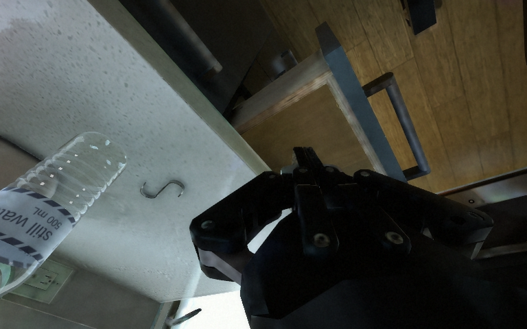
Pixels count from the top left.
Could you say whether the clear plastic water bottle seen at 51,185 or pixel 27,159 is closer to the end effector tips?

The clear plastic water bottle seen at 51,185 sits closer.

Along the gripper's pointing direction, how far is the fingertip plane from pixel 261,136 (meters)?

Approximately 0.240 meters.

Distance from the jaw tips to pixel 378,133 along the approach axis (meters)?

I'd say 0.085 meters.

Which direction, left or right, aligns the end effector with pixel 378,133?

Right, I think.

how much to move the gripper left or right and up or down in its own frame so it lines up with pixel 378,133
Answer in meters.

The sideways and vertical offset from the gripper's axis to pixel 378,133 is 0.108 meters to the right and 0.011 meters down.

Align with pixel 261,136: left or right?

Left, as far as I can tell.

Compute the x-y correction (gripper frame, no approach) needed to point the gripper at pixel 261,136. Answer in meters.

You'd move 0.025 meters to the left and 0.071 meters down.

